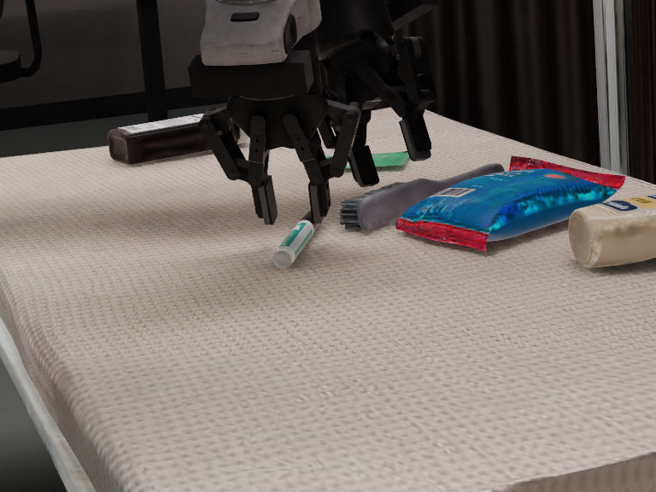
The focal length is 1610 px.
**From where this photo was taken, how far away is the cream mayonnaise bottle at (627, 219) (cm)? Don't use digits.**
One hundred twenty centimetres.

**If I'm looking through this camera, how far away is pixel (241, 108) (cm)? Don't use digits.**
One hundred thirty centimetres.

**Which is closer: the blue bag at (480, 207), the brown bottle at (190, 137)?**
The blue bag.

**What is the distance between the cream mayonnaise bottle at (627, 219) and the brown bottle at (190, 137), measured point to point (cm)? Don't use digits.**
Seventy-three centimetres.

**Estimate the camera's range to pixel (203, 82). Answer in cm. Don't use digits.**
One hundred twenty-two centimetres.

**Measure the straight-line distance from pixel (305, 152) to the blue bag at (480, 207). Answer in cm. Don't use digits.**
Fifteen centimetres.

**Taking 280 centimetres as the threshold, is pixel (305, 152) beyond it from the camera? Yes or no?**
No.

